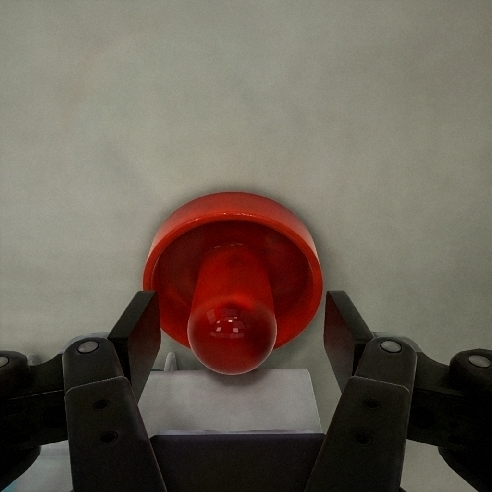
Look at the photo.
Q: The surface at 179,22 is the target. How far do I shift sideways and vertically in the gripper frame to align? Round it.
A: 0.02 meters left / 0.10 meters up
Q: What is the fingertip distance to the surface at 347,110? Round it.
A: approx. 0.08 meters
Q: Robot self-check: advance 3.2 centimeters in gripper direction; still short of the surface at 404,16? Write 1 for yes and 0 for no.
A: 0
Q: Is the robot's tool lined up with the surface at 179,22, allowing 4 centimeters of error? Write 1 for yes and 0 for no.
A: 0
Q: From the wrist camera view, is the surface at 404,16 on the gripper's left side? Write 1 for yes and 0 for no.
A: 0
